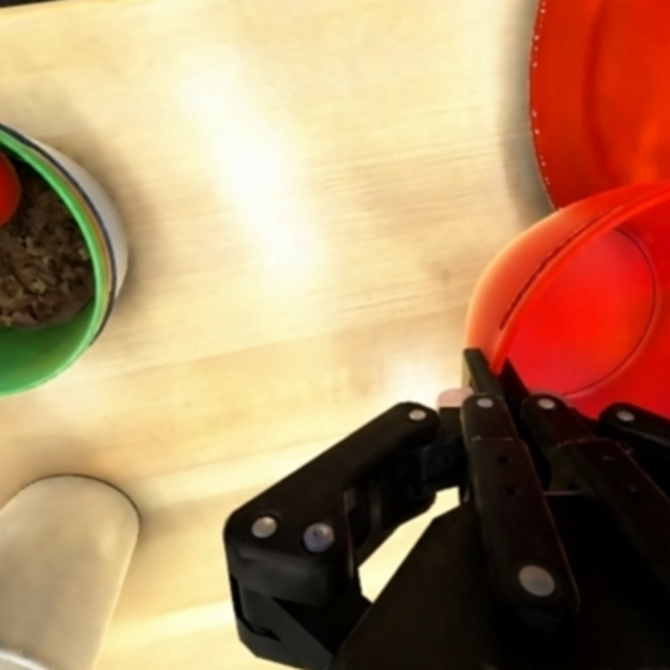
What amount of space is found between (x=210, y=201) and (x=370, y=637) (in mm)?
235

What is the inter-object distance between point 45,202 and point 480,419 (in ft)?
0.727

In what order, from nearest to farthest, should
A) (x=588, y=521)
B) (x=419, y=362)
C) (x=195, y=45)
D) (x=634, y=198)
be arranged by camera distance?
(x=588, y=521)
(x=634, y=198)
(x=195, y=45)
(x=419, y=362)

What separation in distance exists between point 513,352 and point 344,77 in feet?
0.543

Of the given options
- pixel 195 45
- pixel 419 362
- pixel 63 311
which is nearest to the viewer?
pixel 195 45

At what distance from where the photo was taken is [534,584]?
2.40 inches

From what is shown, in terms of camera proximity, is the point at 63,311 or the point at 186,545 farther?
the point at 186,545

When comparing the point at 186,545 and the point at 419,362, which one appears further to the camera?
the point at 186,545

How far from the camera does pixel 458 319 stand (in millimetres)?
287

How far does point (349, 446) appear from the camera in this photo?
0.334ft

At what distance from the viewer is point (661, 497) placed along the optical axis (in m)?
0.075

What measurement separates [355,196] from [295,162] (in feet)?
0.120

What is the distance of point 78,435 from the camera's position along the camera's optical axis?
30.8 cm

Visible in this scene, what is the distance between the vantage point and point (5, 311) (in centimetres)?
25.0

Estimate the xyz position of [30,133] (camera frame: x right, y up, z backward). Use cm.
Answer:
(-14.7, 9.9, -24.3)

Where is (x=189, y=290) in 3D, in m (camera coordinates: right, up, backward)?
(-0.082, 0.026, -0.275)

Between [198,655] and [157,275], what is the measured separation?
12.66 inches

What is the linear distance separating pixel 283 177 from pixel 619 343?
200 mm

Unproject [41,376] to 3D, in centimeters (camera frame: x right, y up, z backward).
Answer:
(-13.1, -1.9, -22.4)

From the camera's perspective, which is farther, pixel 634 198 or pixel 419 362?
pixel 419 362

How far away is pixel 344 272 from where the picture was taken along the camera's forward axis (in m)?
0.273

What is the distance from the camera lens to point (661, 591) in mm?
61

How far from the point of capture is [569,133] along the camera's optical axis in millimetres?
230
